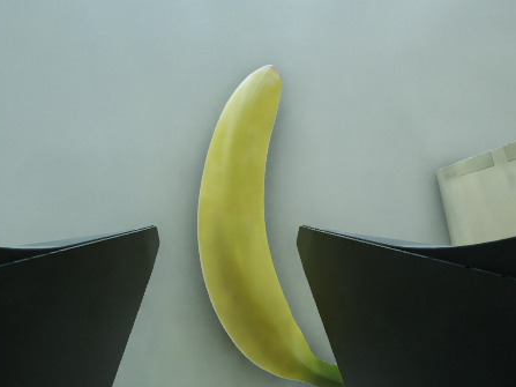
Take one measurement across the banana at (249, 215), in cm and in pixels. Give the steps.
Actual span ≈ 13.7 cm
Edges: (226, 102), (283, 377)
Apparent span = √((283 - 226)² + (377 - 102)²) = 281 px
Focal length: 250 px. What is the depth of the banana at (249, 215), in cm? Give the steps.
Distance from the camera = focal length · actual span / apparent span = 250 · 13.7 / 281 = 12.2 cm
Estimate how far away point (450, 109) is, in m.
0.186
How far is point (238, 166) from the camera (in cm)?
12.9
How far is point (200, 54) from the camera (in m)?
0.202
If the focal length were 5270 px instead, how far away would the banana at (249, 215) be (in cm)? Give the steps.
Distance from the camera = focal length · actual span / apparent span = 5270 · 13.7 / 281 = 256.9 cm
